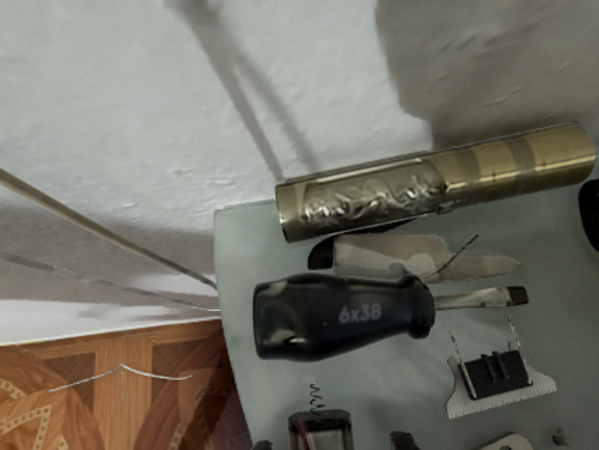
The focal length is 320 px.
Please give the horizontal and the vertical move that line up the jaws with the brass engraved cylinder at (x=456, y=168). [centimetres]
Right 4.4cm, then up 6.8cm.

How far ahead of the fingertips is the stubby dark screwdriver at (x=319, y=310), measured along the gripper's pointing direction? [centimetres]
Roughly 1.9cm.

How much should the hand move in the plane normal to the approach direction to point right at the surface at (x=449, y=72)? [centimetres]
Right 3.0cm, then up 9.5cm.

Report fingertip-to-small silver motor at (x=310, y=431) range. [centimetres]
Roughly 1.2cm.

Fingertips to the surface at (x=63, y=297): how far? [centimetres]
Roughly 31.0cm.

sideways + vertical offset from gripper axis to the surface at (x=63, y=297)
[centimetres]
Left 22.5cm, then down 6.7cm.

